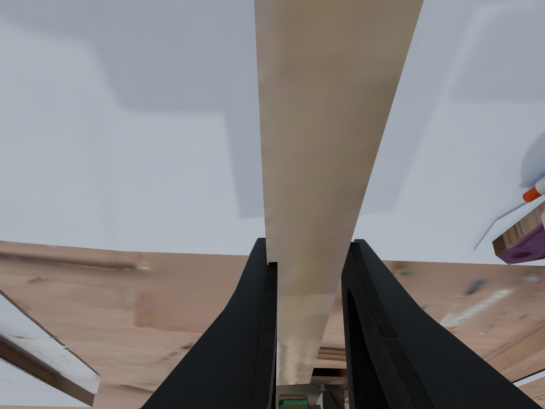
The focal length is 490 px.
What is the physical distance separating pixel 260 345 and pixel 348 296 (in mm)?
45

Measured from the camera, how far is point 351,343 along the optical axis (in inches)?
4.73

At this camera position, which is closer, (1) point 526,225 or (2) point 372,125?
(2) point 372,125

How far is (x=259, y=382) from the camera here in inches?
3.04

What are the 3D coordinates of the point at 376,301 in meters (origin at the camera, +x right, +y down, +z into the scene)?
(0.021, 0.019, 0.098)

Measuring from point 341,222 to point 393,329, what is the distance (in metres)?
0.02

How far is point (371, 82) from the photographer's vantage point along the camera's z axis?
0.06 meters

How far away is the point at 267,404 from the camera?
7.3 cm

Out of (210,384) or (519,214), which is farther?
(519,214)

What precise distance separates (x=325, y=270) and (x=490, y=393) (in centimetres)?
4.9

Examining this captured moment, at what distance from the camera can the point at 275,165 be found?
3.11 inches

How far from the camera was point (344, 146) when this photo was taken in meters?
0.07

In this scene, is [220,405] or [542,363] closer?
[220,405]

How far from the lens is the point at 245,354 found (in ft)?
0.27

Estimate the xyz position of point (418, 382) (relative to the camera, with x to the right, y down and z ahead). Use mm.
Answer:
(23, 28, 77)

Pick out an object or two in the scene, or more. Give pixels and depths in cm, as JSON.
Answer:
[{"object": "orange pen", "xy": [538, 191], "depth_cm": 24.6}]

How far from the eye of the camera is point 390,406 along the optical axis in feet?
0.28

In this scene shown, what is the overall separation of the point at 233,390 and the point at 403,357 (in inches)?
1.13
